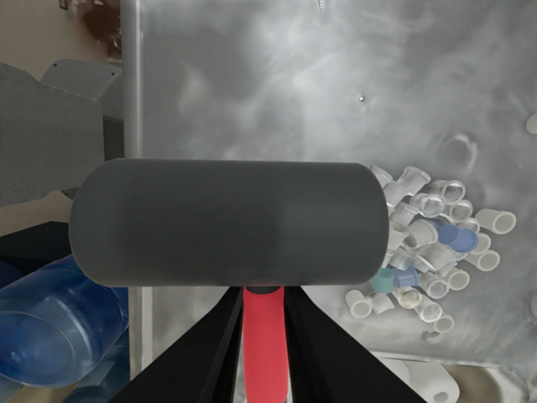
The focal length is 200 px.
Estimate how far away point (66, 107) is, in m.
0.34
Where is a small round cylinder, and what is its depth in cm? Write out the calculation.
Position in the image: (446, 322)
Edges: (434, 330), (450, 316)
Apparent size = sqrt((450 - 434)**2 + (330 - 316)**2) = 21 px
Physical size ~ 2.0 cm
Distance from the camera = focal length * physical size / apparent size = 200 * 2.0 / 21 = 19.0 cm
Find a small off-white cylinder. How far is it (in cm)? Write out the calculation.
Position in the image: (425, 234)
Edges: (415, 221), (422, 245)
Apparent size = sqrt((422 - 415)**2 + (245 - 221)**2) = 25 px
Physical size ~ 2.0 cm
Distance from the camera = focal length * physical size / apparent size = 200 * 2.0 / 25 = 16.0 cm
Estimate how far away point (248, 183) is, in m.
0.07
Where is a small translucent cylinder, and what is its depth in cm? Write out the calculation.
Position in the image: (435, 284)
Edges: (427, 294), (436, 276)
Apparent size = sqrt((436 - 427)**2 + (294 - 276)**2) = 20 px
Physical size ~ 1.9 cm
Distance from the camera = focal length * physical size / apparent size = 200 * 1.9 / 20 = 19.0 cm
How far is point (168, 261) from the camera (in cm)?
6.4
